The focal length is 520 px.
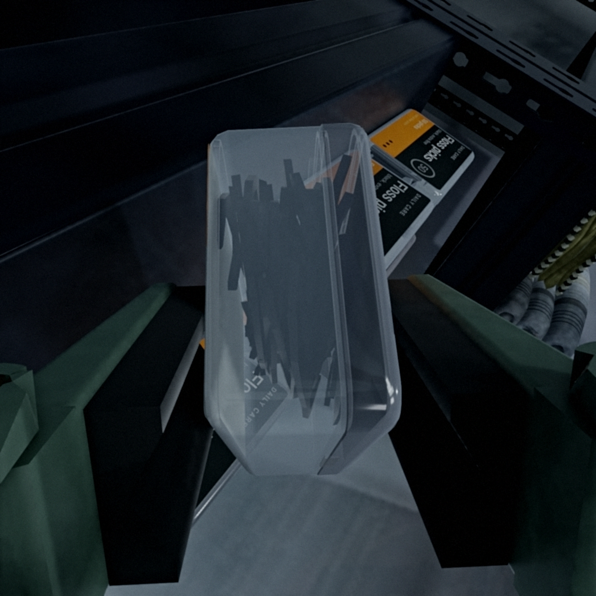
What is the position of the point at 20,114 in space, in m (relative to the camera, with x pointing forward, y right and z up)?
(0.134, -0.072, 0.048)

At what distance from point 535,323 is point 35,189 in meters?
0.47

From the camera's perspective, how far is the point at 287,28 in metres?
0.24

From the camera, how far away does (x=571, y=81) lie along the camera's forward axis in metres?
0.38

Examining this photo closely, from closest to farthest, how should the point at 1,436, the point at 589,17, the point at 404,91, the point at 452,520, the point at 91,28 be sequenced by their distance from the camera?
1. the point at 1,436
2. the point at 452,520
3. the point at 404,91
4. the point at 91,28
5. the point at 589,17

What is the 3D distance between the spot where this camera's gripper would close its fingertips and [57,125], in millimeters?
93

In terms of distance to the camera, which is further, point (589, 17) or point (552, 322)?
point (589, 17)

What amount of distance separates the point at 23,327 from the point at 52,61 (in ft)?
0.27

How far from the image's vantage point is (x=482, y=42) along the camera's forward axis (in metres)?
0.36

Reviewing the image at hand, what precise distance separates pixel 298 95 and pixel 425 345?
0.16 meters

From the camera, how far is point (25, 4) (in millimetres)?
622

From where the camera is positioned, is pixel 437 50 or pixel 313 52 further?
pixel 437 50

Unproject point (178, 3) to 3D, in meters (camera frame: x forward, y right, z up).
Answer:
(0.846, -0.195, 0.479)

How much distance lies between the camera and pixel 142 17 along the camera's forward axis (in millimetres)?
799

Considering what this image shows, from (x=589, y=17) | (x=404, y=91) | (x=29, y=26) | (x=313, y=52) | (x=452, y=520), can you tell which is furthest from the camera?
(x=589, y=17)

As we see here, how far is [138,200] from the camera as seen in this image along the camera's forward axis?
0.13 m

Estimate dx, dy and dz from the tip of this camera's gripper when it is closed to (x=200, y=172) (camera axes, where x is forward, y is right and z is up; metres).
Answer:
(0.052, -0.028, 0.044)

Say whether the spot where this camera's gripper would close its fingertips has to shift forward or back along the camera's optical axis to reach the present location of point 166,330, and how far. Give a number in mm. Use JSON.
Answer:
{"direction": "back", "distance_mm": 28}

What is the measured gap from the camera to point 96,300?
148 mm

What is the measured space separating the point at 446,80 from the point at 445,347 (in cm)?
142.3

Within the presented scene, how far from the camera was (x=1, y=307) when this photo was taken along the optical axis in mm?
112

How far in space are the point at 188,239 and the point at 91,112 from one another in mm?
48

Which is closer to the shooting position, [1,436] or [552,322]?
[1,436]

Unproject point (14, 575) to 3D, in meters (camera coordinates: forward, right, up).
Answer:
(0.041, -0.023, -0.022)

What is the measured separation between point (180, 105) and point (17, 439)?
0.471 ft

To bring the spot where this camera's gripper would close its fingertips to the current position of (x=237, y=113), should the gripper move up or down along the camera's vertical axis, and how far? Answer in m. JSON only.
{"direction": "up", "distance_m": 0.069}

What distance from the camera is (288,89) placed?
0.20m
